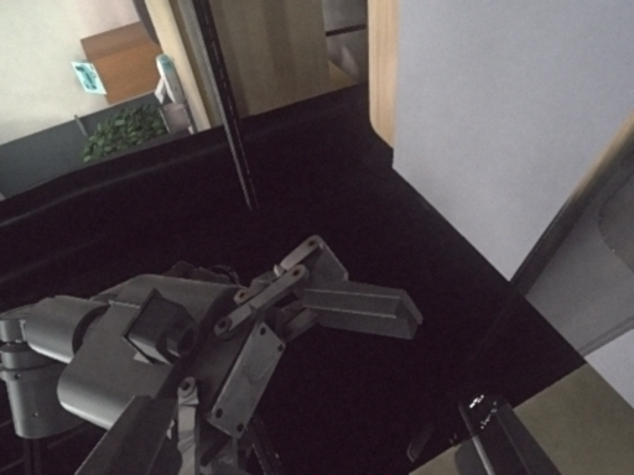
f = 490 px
What's the distance from my viewpoint to point (504, 465) in metres? Answer: 0.111 meters
Hey, which is nearer the camera, point (260, 121) or point (121, 371)? Answer: Point (121, 371)
How far into the scene is point (108, 426), counting from the camera in metres? Answer: 0.259 meters
Depth to point (87, 281), please. In metres, please. Answer: 1.483 meters
how far away is point (87, 281) from point (592, 90)
In metres, please. Answer: 1.463 meters
Please report the distance between the lens and point (592, 90). In metres, please. Answer: 0.359 meters
